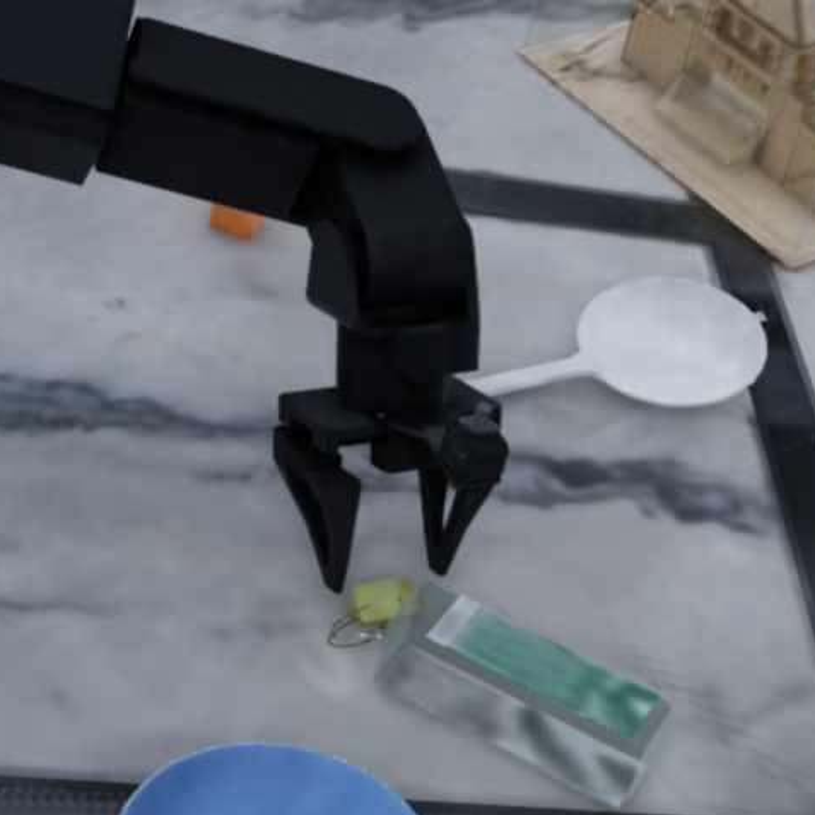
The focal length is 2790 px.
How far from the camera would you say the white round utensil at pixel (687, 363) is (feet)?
5.7
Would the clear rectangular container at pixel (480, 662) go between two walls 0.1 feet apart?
No
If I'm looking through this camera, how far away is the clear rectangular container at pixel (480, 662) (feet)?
4.6
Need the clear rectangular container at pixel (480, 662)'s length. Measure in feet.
0.5
